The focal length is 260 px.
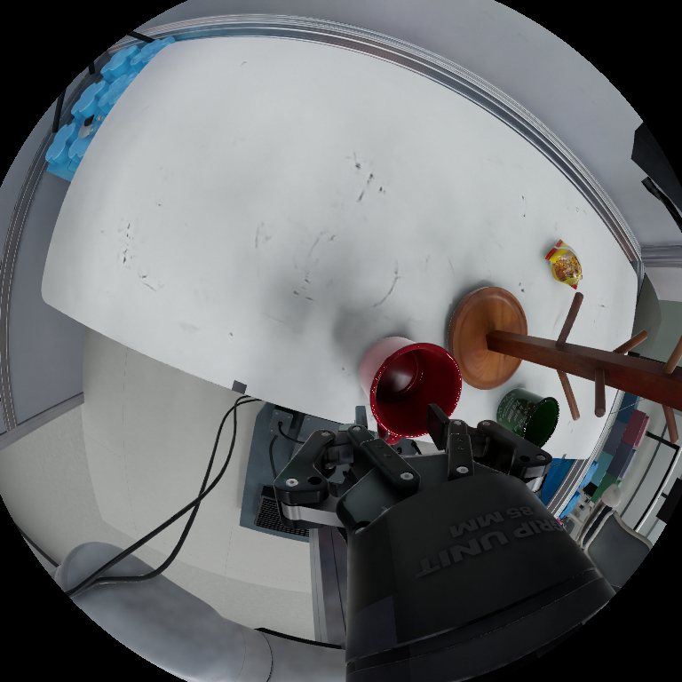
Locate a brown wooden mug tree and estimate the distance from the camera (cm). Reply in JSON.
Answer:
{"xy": [474, 341], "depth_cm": 31.7}

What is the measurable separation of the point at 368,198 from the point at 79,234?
466 millimetres

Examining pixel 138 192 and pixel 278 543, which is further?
pixel 278 543

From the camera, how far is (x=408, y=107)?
273 mm

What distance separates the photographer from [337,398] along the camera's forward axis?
1.064ft

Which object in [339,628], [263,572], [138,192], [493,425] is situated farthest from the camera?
[263,572]

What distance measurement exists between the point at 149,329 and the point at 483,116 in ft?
2.10

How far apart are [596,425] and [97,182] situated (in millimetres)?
1230

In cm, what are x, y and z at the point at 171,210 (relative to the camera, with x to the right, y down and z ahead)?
(-22.6, -17.4, 26.1)

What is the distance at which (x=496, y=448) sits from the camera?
0.436 ft

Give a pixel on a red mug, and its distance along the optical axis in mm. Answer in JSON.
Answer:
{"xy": [398, 371], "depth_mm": 325}

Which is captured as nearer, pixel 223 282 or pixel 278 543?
pixel 223 282

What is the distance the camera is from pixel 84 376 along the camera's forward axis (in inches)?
29.89

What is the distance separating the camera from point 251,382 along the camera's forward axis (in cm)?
30.8

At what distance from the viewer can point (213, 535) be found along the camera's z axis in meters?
0.94

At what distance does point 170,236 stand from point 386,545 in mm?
372

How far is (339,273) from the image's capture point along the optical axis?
30.2 cm

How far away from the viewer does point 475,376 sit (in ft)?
1.07

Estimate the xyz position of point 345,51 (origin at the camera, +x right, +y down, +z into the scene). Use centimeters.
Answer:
(0.8, -50.3, 24.0)
